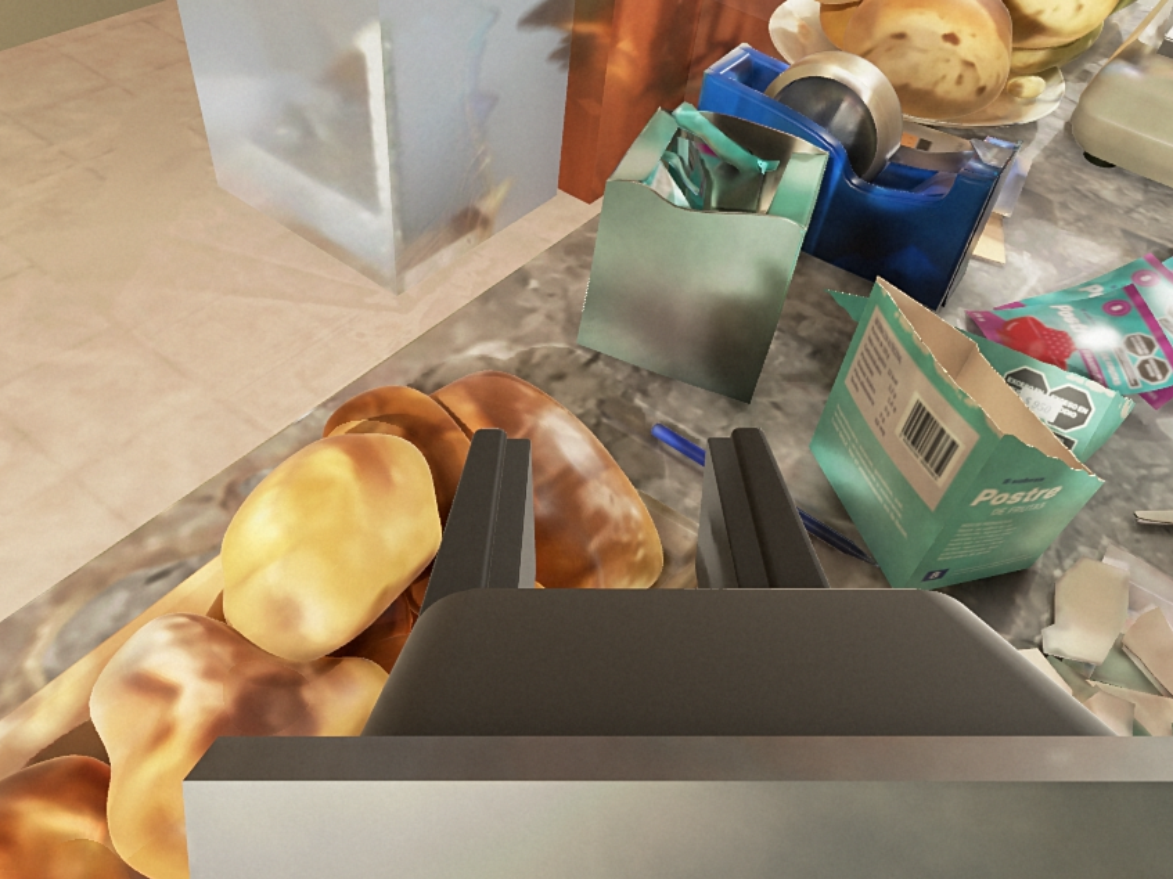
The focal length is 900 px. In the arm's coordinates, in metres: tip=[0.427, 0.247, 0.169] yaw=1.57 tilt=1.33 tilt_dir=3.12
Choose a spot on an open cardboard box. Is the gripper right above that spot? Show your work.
Open cardboard box: pixel (939, 512)
Spot straight below the gripper: (541, 863)
Gap right in the picture ≈ 0.184 m
Gap up in the picture ≈ 0.182 m
Picture right, in the arm's axes = (cos(yaw), sin(yaw)) = (cos(1.57), sin(1.57)) = (0.001, 1.000)
Picture up, in the arm's axes = (-sin(yaw), cos(yaw)) = (-1.000, 0.001)
Move = gap right × picture right + gap up × picture up = 0.184 × (0.001, 1.000) + 0.182 × (-1.000, 0.001) = (-0.182, 0.184) m
Target = tip + move = (0.427, 0.247) + (-0.182, 0.184) = (0.245, 0.431) m
Distance to move = √((-0.182)² + 0.184²) = 0.259 m
Lined up (within 0.02 m)? 0.259 ≥ 0.02, so no
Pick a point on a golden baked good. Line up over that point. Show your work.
Golden baked good: pixel (348, 496)
Spot straight below the gripper: (541, 863)
Gap right in the picture ≈ -0.074 m
Gap up in the picture ≈ 0.136 m
Picture right, in the arm's axes = (cos(yaw), sin(yaw)) = (cos(1.57), sin(1.57)) = (0.001, 1.000)
Picture up, in the arm's axes = (-sin(yaw), cos(yaw)) = (-1.000, 0.001)
Move = gap right × picture right + gap up × picture up = -0.074 × (0.001, 1.000) + 0.136 × (-1.000, 0.001) = (-0.136, -0.074) m
Target = tip + move = (0.427, 0.247) + (-0.136, -0.074) = (0.291, 0.173) m
Distance to move = √((-0.136)² + (-0.074)²) = 0.155 m
Lined up to begin with (within 0.02 m)? 0.155 ≥ 0.02, so no
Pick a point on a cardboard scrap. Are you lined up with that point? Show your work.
Cardboard scrap: pixel (1151, 624)
Spot straight below the gripper: (541, 863)
Gap right in the picture ≈ 0.313 m
Gap up in the picture ≈ 0.163 m
Picture right, in the arm's axes = (cos(yaw), sin(yaw)) = (cos(1.57), sin(1.57)) = (0.001, 1.000)
Picture up, in the arm's axes = (-sin(yaw), cos(yaw)) = (-1.000, 0.001)
Move = gap right × picture right + gap up × picture up = 0.313 × (0.001, 1.000) + 0.163 × (-1.000, 0.001) = (-0.163, 0.313) m
Target = tip + move = (0.427, 0.247) + (-0.163, 0.313) = (0.264, 0.560) m
Distance to move = √((-0.163)² + 0.313²) = 0.353 m
Lined up (within 0.02 m)? 0.353 ≥ 0.02, so no
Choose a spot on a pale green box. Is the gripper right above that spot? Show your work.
Pale green box: pixel (729, 283)
Spot straight below the gripper: (541, 863)
Gap right in the picture ≈ 0.094 m
Gap up in the picture ≈ 0.313 m
Picture right, in the arm's axes = (cos(yaw), sin(yaw)) = (cos(1.57), sin(1.57)) = (0.001, 1.000)
Picture up, in the arm's axes = (-sin(yaw), cos(yaw)) = (-1.000, 0.001)
Move = gap right × picture right + gap up × picture up = 0.094 × (0.001, 1.000) + 0.313 × (-1.000, 0.001) = (-0.313, 0.094) m
Target = tip + move = (0.427, 0.247) + (-0.313, 0.094) = (0.114, 0.341) m
Distance to move = √((-0.313)² + 0.094²) = 0.327 m
Lined up (within 0.02 m)? 0.327 ≥ 0.02, so no
